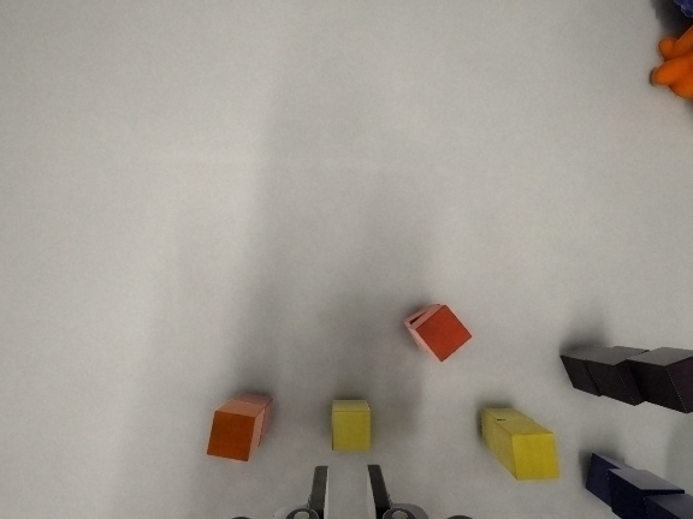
1. Which has the larger distance to the camera, the dark purple cube at column 669, row 387 or the spot at column 629, row 288? Return JSON.
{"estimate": "spot at column 629, row 288"}
2. If I drew a straight line from the spot at column 629, row 288 to the red cube at column 446, row 338, how long would it be in cm? Return JSON.
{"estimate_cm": 17.2}
3. Say the depth of the red cube at column 446, row 338. Measure in cm. Return JSON.
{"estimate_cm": 20.4}
4. Camera distance of the yellow cube at column 347, row 431 in cm? Return JSON.
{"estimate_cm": 22.0}
5. How far is the spot at column 48, row 237 from me, looking through this camera in cm? Return JSON.
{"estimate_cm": 26.7}
6. What's the 3D distance the dark purple cube at column 669, row 387 to the yellow cube at column 347, row 431 in cm? Return JSON.
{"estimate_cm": 18.4}
7. How far is the spot at column 120, row 258 from me, looking through this camera in cm? Return JSON.
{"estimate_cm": 26.4}
8. The spot at column 83, row 29 — depth in cm? Return JSON.
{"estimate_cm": 29.6}
